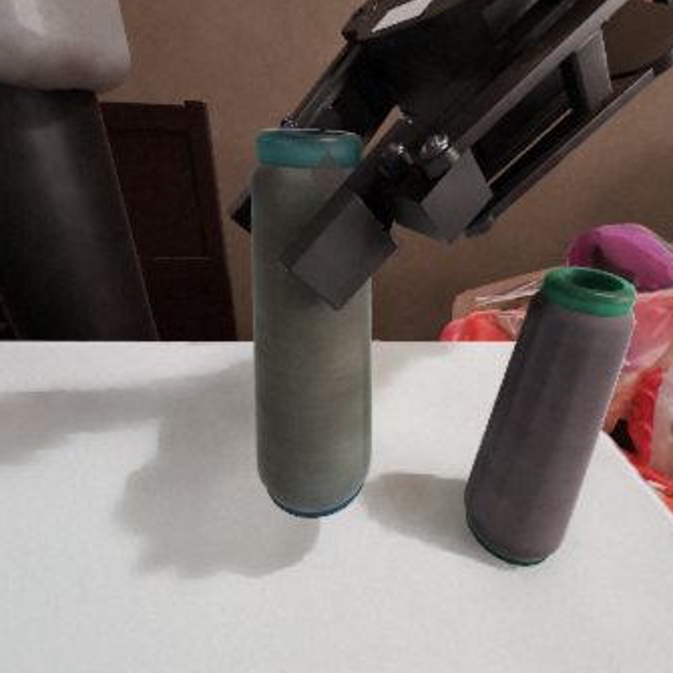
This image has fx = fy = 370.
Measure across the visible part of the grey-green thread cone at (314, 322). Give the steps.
Real size ≈ 2.9 cm
Edge pixels: (253, 324), (371, 321)
Apparent size = √((371 − 253)² + (324 − 321)²) = 118 px
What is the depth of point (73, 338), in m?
0.384
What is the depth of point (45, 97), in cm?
30.8
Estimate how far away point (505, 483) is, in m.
0.126
